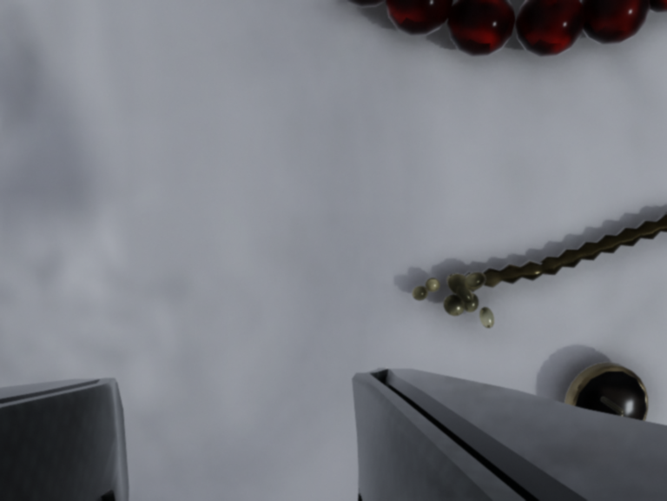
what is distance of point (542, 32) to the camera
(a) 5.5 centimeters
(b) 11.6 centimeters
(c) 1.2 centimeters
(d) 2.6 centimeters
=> b
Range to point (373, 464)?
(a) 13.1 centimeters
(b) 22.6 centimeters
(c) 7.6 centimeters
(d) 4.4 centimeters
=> d
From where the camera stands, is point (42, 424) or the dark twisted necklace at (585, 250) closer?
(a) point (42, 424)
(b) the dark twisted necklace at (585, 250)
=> a
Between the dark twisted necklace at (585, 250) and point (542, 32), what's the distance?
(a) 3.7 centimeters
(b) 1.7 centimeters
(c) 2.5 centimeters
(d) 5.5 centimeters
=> a
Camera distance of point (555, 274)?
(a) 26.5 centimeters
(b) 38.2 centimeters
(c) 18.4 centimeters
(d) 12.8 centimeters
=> d
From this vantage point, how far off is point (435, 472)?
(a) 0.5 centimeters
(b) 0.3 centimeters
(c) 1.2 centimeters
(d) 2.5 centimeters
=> d
